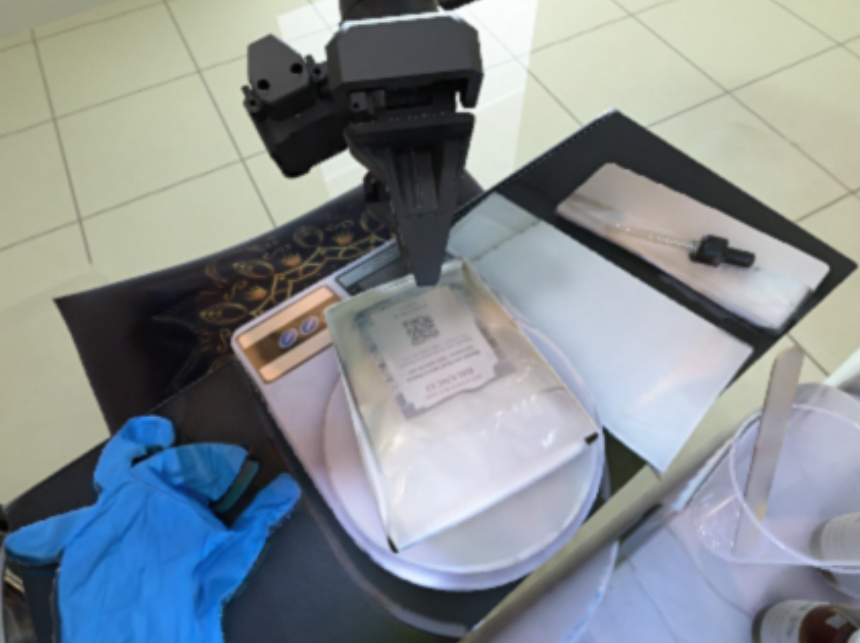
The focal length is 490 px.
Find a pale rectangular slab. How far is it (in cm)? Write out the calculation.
Pixel: (771, 284)
Edges: (586, 179), (804, 303)
Size in pixels = √((804 − 586)² + (303 − 179)²) = 251 px
True size ≈ 17.2 cm
Depth = focal length × true size ÷ size in pixels = 490 × 17.2 ÷ 251 = 33.6 cm
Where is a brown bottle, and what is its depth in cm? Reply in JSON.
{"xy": [807, 635], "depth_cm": 22.1}
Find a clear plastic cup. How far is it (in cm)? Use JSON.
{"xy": [832, 511], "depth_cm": 24.2}
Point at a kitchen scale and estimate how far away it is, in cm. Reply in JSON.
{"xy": [311, 403], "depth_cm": 28.7}
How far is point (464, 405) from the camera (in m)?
0.252
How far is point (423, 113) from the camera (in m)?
0.216
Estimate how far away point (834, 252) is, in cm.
34.7
